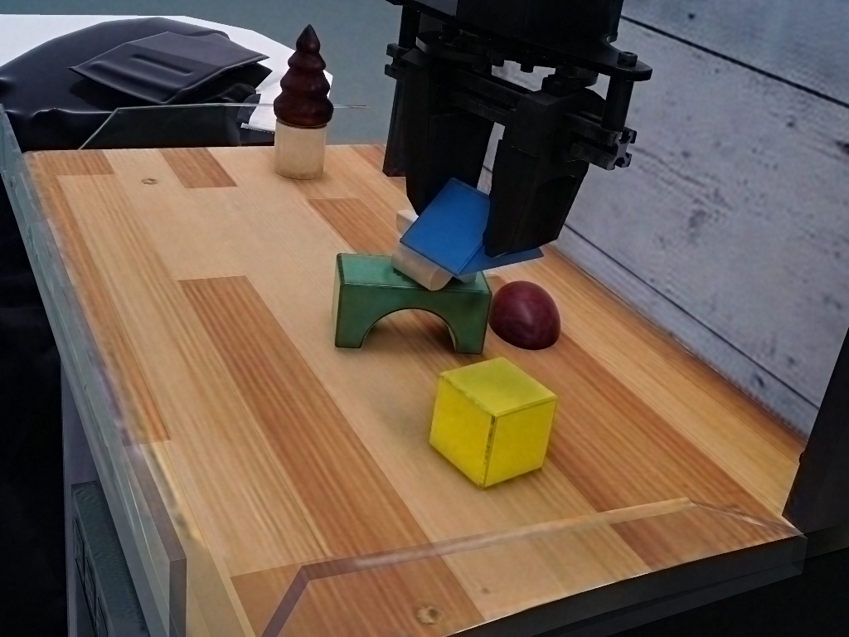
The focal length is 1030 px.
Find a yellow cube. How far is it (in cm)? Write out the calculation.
Pixel: (509, 431)
Edges: (433, 411), (550, 434)
Apparent size = √((550 − 433)² + (434 − 411)²) = 119 px
Real size ≈ 4.0 cm
Distance from the camera = focal length × real size / apparent size = 1030 × 4.0 / 119 = 34.6 cm
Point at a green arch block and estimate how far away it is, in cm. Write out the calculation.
Pixel: (355, 301)
Edges: (332, 299), (489, 310)
Apparent size = √((489 − 332)² + (310 − 299)²) = 157 px
Real size ≈ 6.2 cm
Distance from the camera = focal length × real size / apparent size = 1030 × 6.2 / 157 = 40.7 cm
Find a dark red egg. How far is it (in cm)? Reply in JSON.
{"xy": [531, 304], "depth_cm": 43.4}
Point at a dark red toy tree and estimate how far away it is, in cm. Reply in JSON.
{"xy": [303, 97], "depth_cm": 55.5}
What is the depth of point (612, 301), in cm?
48.3
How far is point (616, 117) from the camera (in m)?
0.28
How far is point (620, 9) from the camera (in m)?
0.31
